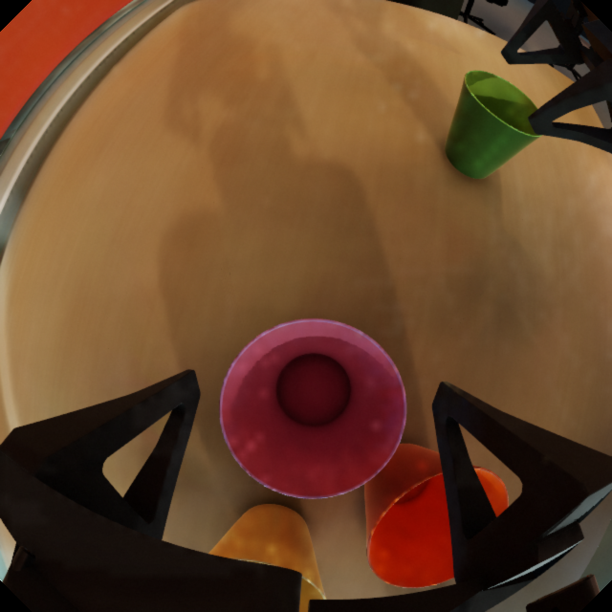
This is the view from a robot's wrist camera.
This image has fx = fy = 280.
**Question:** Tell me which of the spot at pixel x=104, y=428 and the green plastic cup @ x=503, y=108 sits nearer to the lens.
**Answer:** the spot at pixel x=104, y=428

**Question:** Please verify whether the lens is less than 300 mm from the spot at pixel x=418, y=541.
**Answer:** yes

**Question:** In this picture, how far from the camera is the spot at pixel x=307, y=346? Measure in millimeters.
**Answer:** 165 mm

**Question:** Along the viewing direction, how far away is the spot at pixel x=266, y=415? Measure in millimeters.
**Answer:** 154 mm

